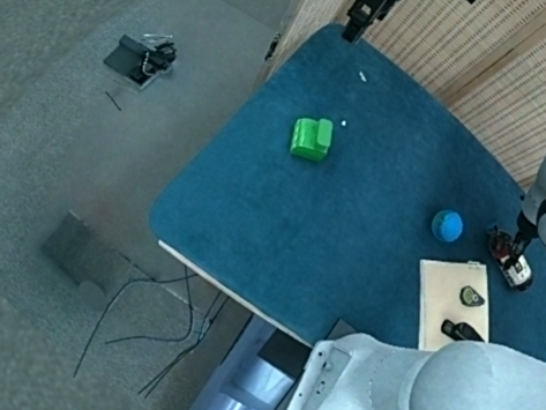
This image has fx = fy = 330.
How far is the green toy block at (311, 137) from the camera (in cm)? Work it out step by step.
True size: about 7.4 cm
Endpoints: (308, 158), (315, 120)
Apparent size = sqrt((315 - 308)^2 + (158 - 120)^2) = 39 px
Distance = focal length * true size / apparent size = 330 * 7.4 / 39 = 62.6 cm
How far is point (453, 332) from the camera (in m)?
0.606
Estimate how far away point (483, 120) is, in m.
1.022
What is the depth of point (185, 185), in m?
0.544
